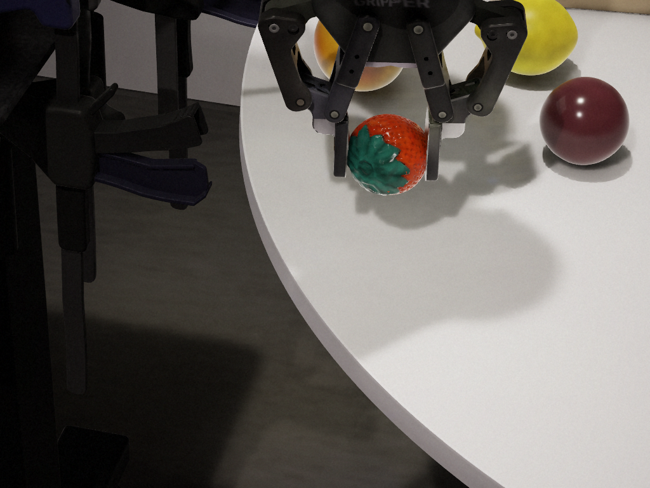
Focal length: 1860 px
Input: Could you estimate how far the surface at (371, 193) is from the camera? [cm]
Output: 108.9 centimetres
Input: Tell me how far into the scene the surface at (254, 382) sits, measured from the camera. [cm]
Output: 207.8 centimetres
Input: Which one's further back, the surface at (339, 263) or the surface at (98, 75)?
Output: the surface at (98, 75)
